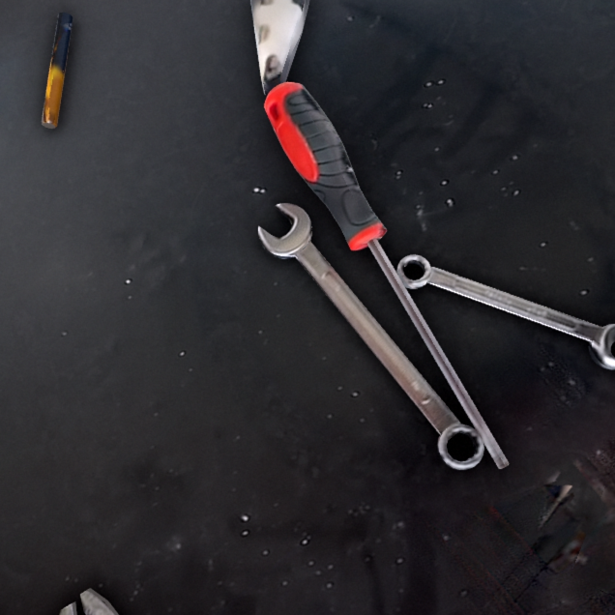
distance camera to the large silver wrench @ (336, 294) = 0.411 m.
the small silver wrench @ (508, 302) distance from viewpoint = 0.404 m.
pixel (608, 329) range from camera = 0.398 m.
estimated depth of pixel (351, 177) = 0.407 m.
depth reading for pixel (344, 313) = 0.408 m.
the small silver wrench @ (508, 302) → the large silver wrench @ (336, 294) length = 0.099 m.
pixel (344, 313) → pixel (351, 177) length = 0.080 m.
pixel (304, 14) depth estimate = 0.448 m.
